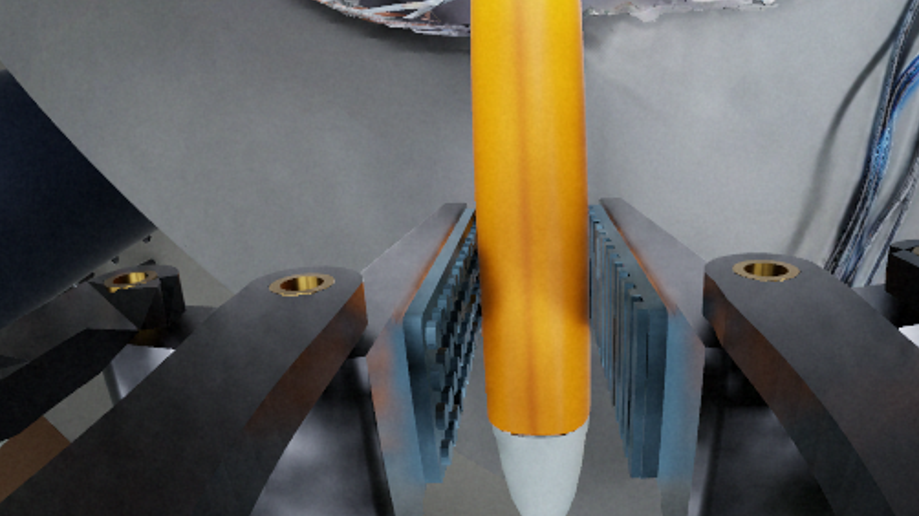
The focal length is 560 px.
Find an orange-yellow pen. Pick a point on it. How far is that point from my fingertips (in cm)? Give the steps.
Where the fingertips would meet: pixel (534, 260), depth ≈ 11.3 cm
Orange-yellow pen: pixel (533, 315), depth ≈ 10.0 cm
Forward = object depth − fingertip depth = 10.0 − 11.3 = -1.3 cm
Right of the fingertips ≈ 0.0 cm
Down from the fingertips ≈ 0.8 cm
Distance = √(forward² + right² + down²) = √((-1.3)² + 0.0² + 0.8²) = 1.5 cm
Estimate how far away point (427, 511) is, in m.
1.246
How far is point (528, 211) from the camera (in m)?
0.097
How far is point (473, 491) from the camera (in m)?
1.215
